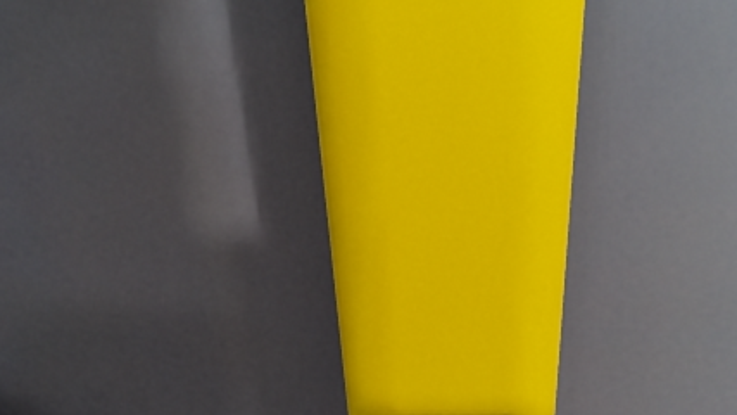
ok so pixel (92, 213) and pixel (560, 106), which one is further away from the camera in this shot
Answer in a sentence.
That's pixel (92, 213).

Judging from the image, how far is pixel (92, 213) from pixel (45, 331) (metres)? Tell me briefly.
0.024 meters or so.

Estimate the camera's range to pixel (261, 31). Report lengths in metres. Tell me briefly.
Approximately 0.093 meters.

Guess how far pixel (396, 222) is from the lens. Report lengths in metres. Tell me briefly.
Close to 0.065 meters.

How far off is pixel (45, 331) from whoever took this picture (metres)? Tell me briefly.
About 0.123 meters from the camera.

